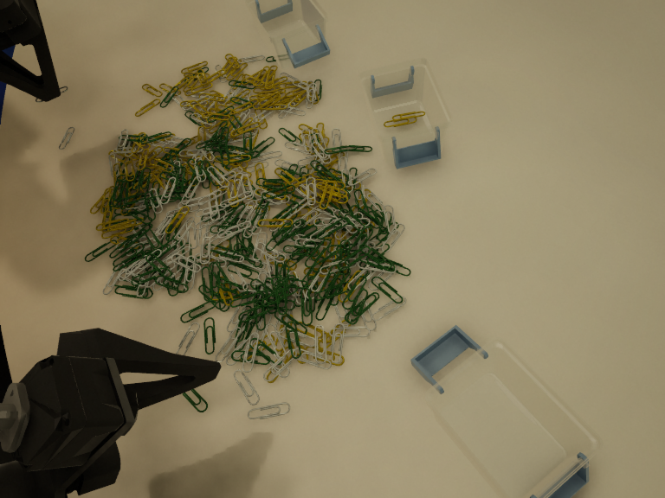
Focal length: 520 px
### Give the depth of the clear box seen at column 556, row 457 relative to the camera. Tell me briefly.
Maybe 30.9 cm.

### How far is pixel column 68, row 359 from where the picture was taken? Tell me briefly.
Looks like 16.1 cm.

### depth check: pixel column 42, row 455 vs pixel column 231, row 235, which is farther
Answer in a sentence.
Pixel column 231, row 235 is further.

